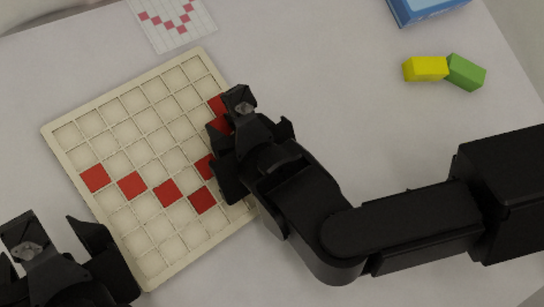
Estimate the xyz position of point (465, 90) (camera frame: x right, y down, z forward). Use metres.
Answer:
(0.294, -0.096, 0.800)

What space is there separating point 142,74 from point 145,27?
6.8cm

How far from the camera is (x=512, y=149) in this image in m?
0.49

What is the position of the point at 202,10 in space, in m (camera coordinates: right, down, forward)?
(-0.094, -0.191, 0.700)

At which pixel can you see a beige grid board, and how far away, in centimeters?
(143, 115), 63.8 centimeters

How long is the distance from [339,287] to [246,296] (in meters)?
0.12

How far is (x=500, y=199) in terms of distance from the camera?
0.46 metres

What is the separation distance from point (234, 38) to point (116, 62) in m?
0.16

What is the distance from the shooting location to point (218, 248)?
2.070ft

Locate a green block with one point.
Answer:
[468, 72]

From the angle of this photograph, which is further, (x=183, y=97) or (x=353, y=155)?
(x=353, y=155)

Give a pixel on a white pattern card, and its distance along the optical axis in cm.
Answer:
(174, 24), 68.4 cm

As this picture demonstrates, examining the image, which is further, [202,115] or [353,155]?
[353,155]

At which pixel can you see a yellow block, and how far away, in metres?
(412, 68), 0.751 metres

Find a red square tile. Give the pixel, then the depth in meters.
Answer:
(95, 173), 0.601 meters

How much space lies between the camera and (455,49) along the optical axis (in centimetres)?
81.6

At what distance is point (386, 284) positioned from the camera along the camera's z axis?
0.68 m

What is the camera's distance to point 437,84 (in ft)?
2.58

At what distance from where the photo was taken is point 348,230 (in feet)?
1.55

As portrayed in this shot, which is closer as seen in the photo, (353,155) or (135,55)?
(135,55)

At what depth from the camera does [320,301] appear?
25.67 inches

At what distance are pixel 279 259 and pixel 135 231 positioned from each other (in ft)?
0.58
